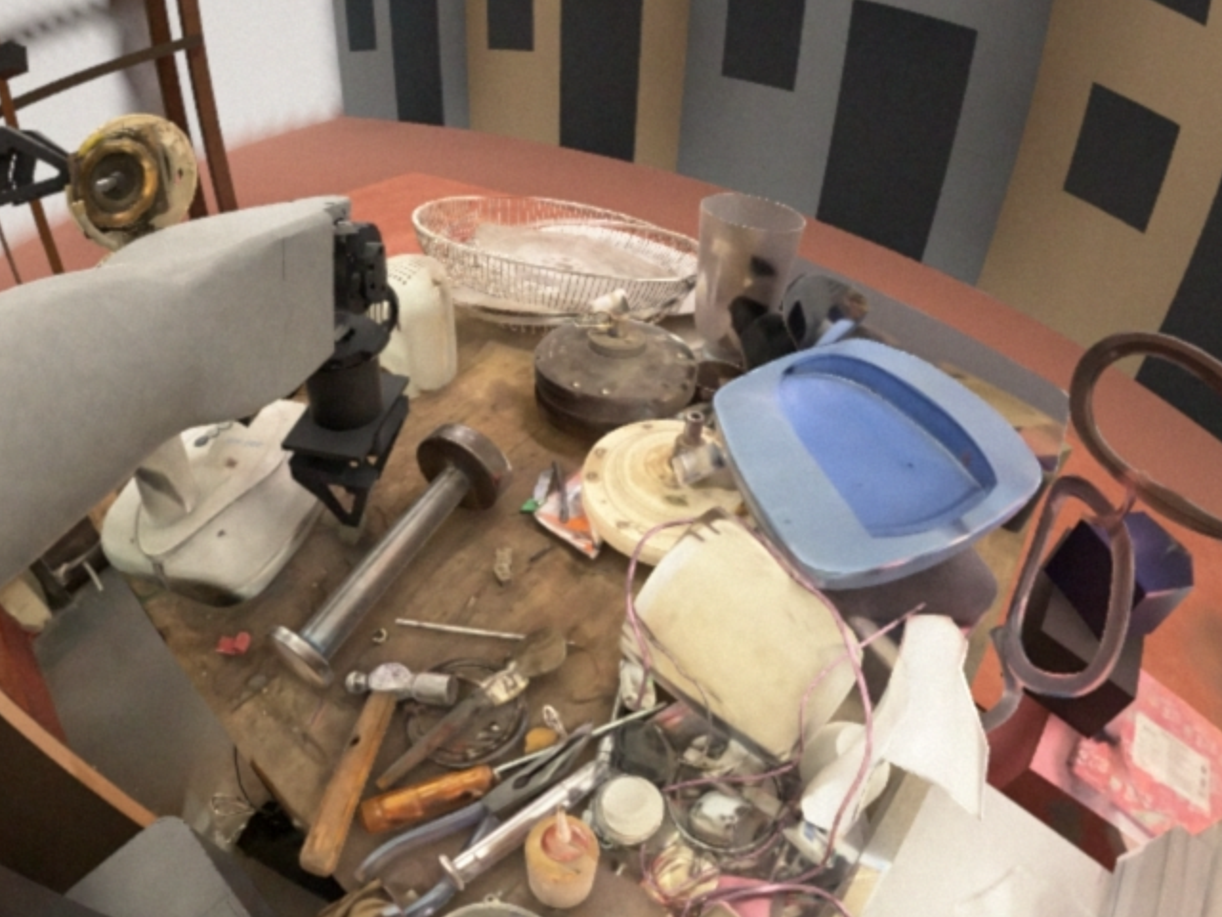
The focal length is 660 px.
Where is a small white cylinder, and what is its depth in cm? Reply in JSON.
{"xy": [621, 816], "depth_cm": 38.2}
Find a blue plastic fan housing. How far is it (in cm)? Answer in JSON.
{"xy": [831, 461], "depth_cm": 46.1}
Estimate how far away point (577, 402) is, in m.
0.63
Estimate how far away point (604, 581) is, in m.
0.55
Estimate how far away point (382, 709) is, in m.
0.43
